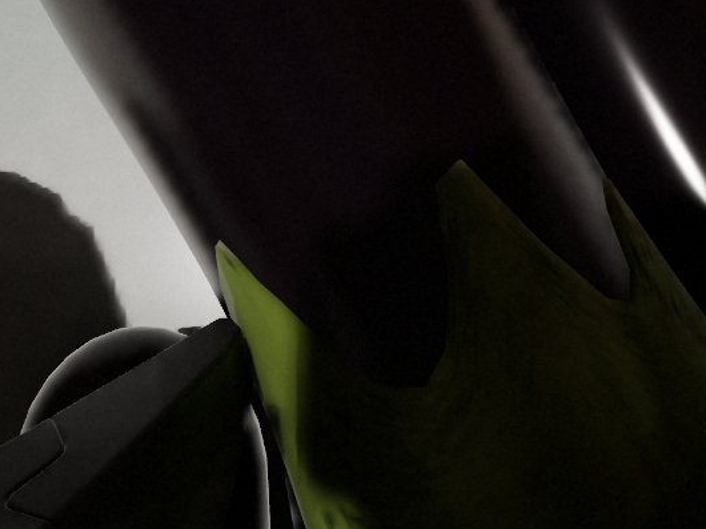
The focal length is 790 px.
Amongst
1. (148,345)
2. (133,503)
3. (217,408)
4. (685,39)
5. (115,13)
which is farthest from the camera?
(148,345)

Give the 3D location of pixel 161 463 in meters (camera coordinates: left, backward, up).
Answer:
(0.018, -0.077, -0.019)

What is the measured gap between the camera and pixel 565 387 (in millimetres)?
76

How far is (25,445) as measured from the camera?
0.071m

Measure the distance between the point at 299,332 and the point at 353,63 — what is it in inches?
1.36

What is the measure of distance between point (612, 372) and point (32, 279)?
0.607 feet

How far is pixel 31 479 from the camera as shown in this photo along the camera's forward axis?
0.216ft

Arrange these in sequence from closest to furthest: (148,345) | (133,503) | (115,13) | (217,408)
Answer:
1. (133,503)
2. (217,408)
3. (115,13)
4. (148,345)

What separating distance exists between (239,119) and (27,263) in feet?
0.467

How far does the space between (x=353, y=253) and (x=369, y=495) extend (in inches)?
1.04

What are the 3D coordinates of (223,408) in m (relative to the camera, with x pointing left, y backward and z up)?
(0.015, -0.094, -0.017)

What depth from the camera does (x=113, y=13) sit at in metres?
0.122

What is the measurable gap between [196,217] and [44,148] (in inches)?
5.14

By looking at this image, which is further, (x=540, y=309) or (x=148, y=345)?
(x=148, y=345)

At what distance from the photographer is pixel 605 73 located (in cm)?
14.9

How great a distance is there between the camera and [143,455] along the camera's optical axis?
0.073 m

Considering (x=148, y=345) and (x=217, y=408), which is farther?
(x=148, y=345)

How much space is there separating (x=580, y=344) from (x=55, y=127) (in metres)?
0.185

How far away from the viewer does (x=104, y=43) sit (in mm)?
126

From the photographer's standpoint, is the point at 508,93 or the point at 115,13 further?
the point at 115,13

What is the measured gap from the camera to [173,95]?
11.2 cm

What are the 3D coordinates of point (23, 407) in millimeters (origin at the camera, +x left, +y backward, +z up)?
(91, -222, -39)

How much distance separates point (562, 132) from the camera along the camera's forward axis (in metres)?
0.102
